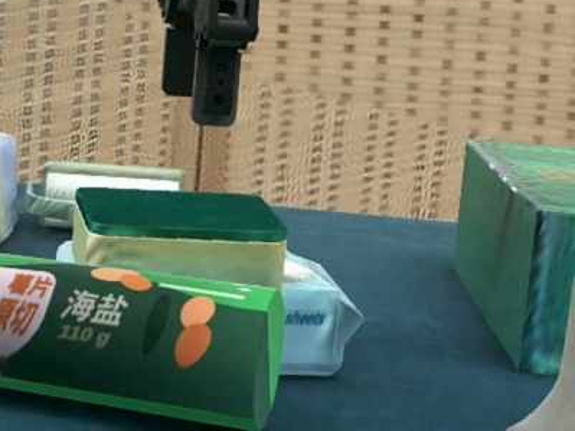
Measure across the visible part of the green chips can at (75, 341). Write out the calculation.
True size: about 6.6 cm
Endpoints: (66, 399), (89, 265)
Size in the image = sqrt((89 - 66)^2 + (399 - 265)^2) = 136 px
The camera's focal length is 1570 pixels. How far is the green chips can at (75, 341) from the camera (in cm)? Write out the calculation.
Depth = focal length * true size / size in the image = 1570 * 6.6 / 136 = 76.2 cm
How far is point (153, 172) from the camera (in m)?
1.154
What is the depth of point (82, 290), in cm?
75.7
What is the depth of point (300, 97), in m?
1.750
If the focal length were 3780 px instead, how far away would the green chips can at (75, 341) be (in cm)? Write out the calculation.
Depth = focal length * true size / size in the image = 3780 * 6.6 / 136 = 183.4 cm
